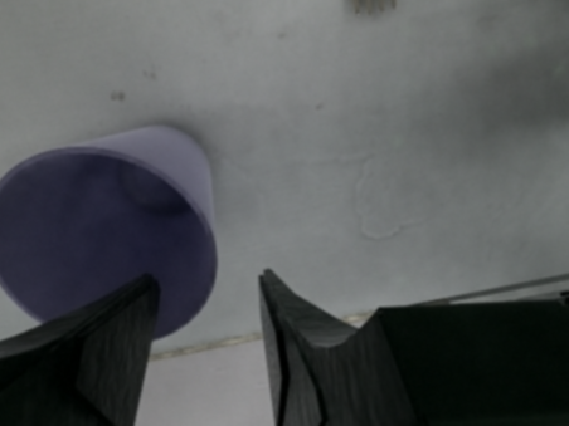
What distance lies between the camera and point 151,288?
0.127 metres

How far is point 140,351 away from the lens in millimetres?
112

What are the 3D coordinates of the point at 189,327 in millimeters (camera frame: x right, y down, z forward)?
(-83, 100, 296)

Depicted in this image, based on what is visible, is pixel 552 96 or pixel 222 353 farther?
pixel 222 353

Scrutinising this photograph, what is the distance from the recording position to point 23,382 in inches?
2.27

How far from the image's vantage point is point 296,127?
0.246 meters

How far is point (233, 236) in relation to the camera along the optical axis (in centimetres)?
26.9

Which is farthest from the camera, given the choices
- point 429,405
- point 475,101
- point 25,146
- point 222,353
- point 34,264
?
point 222,353

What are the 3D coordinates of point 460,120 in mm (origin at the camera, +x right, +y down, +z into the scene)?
(116, -60, 257)

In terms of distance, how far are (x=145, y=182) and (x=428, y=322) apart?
0.240 m

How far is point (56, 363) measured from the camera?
2.67 inches

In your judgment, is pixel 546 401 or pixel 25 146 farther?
pixel 25 146

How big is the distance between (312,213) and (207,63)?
12.2 centimetres

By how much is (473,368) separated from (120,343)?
3.76 inches

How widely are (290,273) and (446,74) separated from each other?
0.173m

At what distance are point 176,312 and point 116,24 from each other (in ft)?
0.558

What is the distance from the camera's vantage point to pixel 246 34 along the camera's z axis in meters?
0.222

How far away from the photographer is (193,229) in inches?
8.54

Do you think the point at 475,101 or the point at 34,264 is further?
the point at 475,101

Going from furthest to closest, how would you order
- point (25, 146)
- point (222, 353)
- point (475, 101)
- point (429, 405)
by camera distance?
point (222, 353)
point (475, 101)
point (25, 146)
point (429, 405)

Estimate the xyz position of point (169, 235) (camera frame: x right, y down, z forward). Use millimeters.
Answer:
(-75, 16, 224)

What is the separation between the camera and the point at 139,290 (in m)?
0.118

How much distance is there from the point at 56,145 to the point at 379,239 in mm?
239
